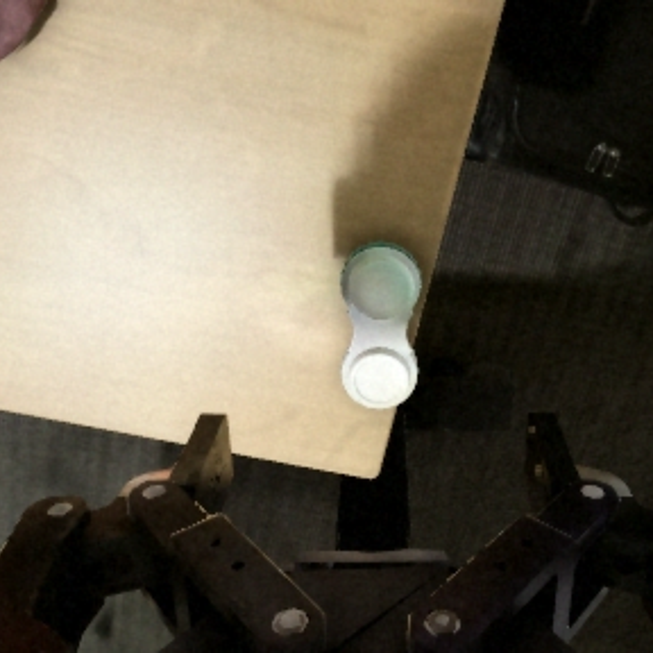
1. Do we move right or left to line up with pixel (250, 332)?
Left.
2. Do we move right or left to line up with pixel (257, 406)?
Left.
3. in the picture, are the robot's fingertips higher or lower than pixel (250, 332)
Lower.
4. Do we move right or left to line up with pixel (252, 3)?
Left.
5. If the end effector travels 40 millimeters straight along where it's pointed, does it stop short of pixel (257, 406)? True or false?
True.
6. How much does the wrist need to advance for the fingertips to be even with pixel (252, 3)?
Approximately 74 millimeters.
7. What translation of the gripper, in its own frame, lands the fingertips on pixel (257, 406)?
55 millimeters left, 36 millimeters down and 77 millimeters forward.
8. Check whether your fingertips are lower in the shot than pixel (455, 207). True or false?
True.
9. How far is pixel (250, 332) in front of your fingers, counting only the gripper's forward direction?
Approximately 76 millimeters.
